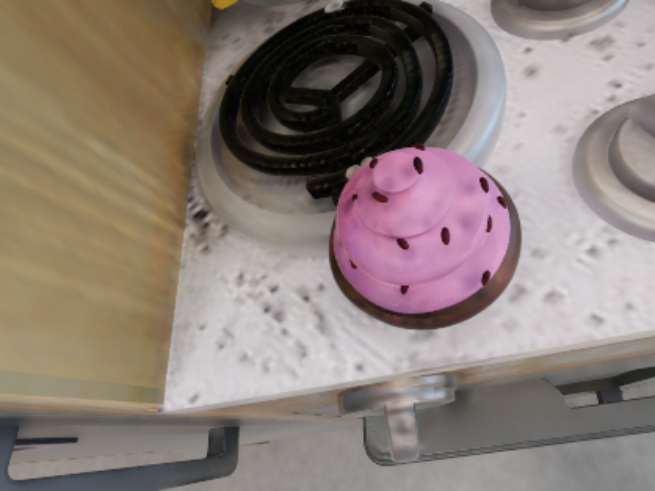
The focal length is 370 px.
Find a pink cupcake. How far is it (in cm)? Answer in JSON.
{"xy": [398, 267], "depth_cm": 7.8}
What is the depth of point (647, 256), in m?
0.106
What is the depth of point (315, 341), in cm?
12.3
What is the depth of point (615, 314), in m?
0.102
